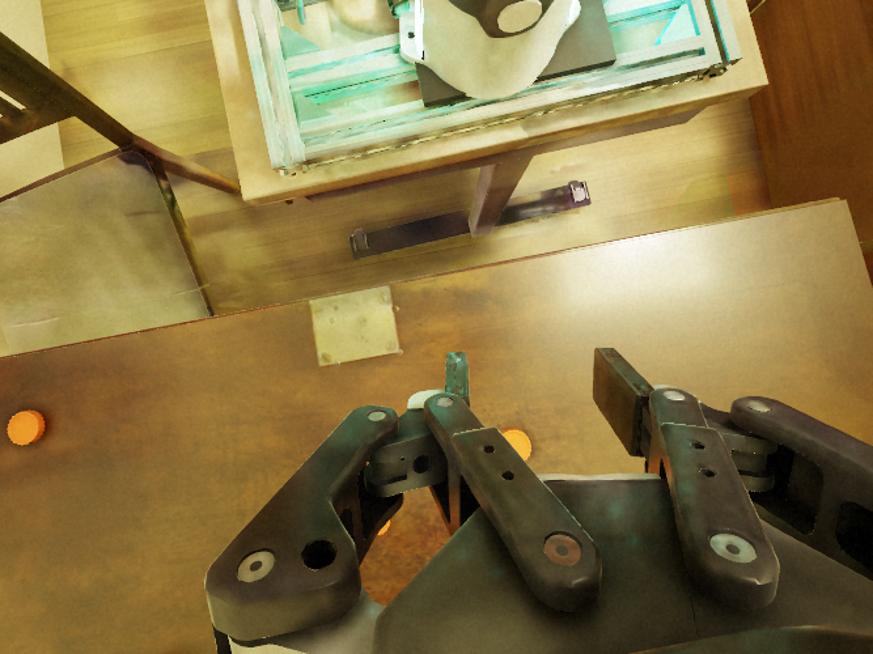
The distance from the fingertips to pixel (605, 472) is 12 in.
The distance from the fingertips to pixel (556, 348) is 10 in.
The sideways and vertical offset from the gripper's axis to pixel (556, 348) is 3 in right and 3 in down.
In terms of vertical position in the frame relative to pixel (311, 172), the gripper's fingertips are further down.
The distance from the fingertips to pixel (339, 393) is 11 in.
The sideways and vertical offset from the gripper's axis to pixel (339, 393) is 5 in left and 5 in down.
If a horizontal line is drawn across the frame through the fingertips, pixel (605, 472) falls below it.
